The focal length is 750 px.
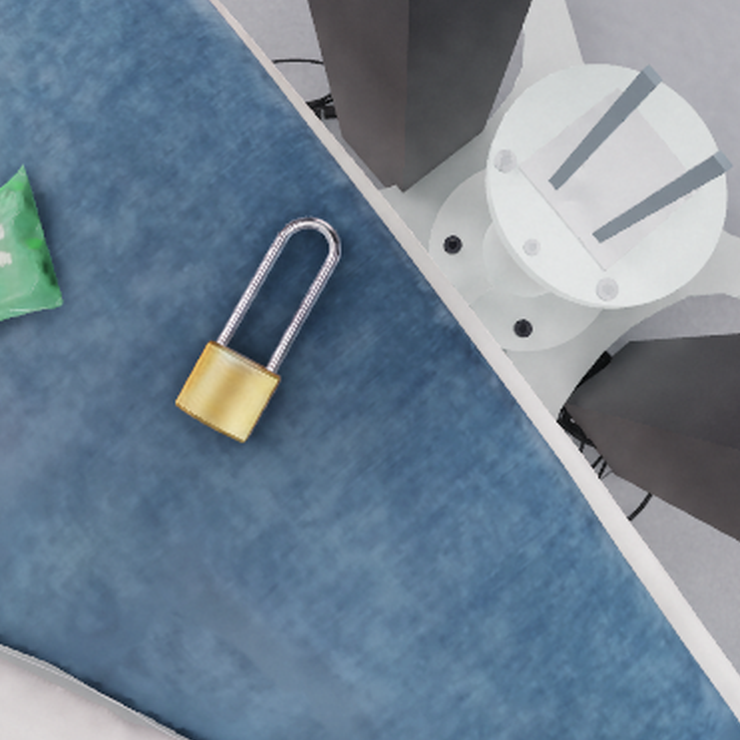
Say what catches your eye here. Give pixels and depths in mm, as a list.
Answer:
- gold padlock [210,391]: 332 mm

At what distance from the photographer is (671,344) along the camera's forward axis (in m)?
0.860

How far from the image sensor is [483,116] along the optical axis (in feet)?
2.892

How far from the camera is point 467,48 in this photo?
0.586 meters

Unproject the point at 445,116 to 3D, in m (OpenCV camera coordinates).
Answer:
(0.079, -0.265, 0.751)

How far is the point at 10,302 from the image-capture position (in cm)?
33.9

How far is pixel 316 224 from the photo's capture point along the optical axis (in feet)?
1.094

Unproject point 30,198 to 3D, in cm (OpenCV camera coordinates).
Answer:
(-16.9, -8.5, 34.1)

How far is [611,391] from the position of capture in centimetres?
88.1

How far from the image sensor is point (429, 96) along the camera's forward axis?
64.3 centimetres

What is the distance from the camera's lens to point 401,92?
0.598 m
